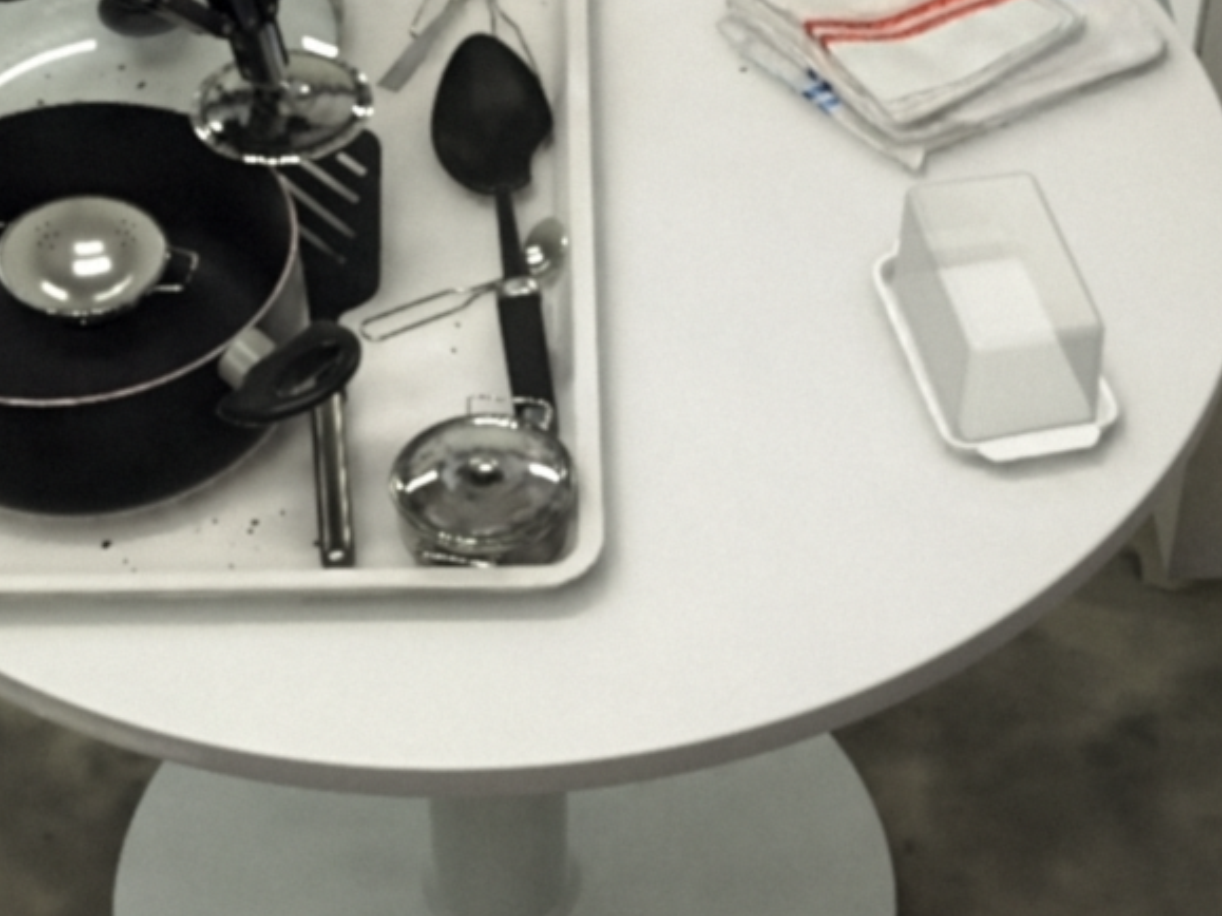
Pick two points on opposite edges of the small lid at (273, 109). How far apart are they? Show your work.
Real span ~ 9.9 cm
Opposite edges: (194, 127), (371, 88)
Span in pixels = sqrt((371 - 194)**2 + (127 - 88)**2) = 181 px
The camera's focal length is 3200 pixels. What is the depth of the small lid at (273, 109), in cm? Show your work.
Depth = focal length * real span / span in pixels = 3200 * 9.9 / 181 = 175.0 cm
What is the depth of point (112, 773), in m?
2.507
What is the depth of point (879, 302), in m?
1.810
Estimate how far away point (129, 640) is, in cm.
165.8
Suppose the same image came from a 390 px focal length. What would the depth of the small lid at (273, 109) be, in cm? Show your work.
Depth = focal length * real span / span in pixels = 390 * 9.9 / 181 = 21.3 cm
